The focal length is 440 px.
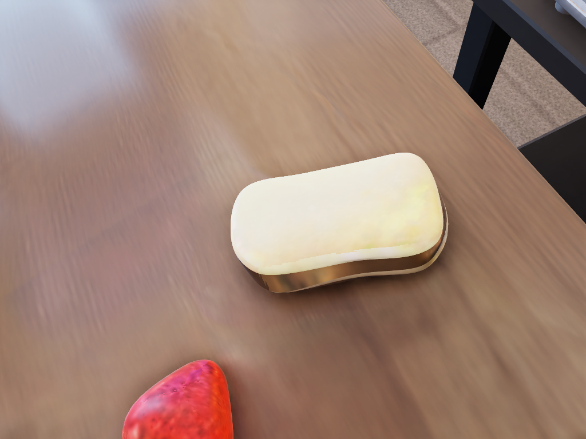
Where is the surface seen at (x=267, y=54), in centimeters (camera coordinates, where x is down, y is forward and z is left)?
(-9.7, 26.0, 1.5)

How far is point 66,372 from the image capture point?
19.1 centimetres

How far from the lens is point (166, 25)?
28.2 cm

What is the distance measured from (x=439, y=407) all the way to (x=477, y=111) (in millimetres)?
144

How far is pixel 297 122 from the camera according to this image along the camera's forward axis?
0.772ft

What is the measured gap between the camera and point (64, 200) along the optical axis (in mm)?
231

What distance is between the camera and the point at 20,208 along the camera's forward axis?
0.761ft

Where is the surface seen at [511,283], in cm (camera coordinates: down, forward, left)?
(2.7, 18.5, -9.2)

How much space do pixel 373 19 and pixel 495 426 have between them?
0.722ft

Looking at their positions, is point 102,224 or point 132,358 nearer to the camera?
point 132,358

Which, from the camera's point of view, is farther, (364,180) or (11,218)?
(11,218)

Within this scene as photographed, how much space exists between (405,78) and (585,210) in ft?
1.120

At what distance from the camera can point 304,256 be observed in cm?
16.9

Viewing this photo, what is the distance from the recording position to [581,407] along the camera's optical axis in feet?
0.533

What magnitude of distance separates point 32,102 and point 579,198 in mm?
509

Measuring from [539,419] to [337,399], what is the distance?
74mm

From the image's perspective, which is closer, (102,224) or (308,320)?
(308,320)

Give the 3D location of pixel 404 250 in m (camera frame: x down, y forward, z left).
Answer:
(0.012, 0.168, -0.042)

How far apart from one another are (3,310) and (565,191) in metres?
0.513

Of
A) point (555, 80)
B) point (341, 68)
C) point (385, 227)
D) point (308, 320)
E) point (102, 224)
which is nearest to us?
point (385, 227)

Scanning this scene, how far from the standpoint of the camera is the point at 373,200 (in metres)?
0.172

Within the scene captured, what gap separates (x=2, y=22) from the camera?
303mm

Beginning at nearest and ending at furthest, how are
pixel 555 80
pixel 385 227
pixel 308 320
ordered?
pixel 385 227, pixel 308 320, pixel 555 80
